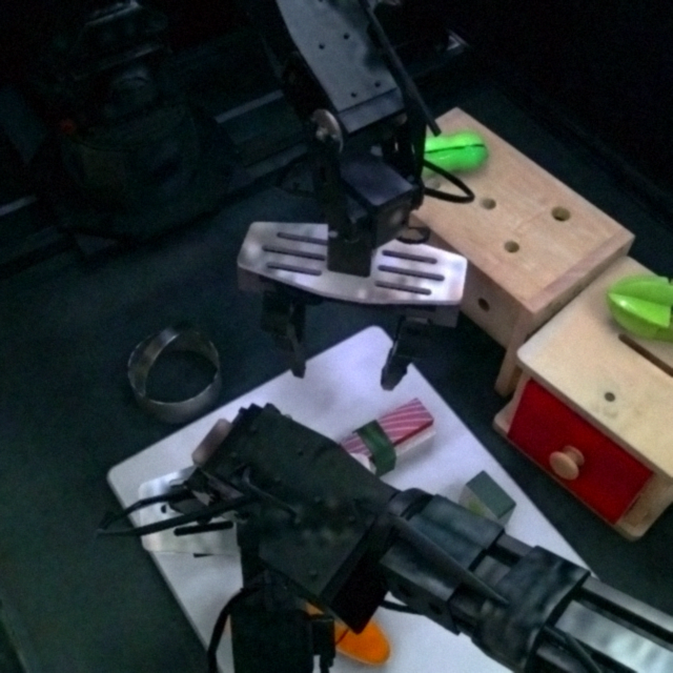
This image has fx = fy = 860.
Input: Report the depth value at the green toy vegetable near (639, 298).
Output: 64.8 centimeters
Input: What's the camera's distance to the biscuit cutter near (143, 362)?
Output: 70.1 centimeters
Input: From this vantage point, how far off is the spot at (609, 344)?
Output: 66.6 centimeters
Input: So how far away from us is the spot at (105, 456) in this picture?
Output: 72.2 centimeters
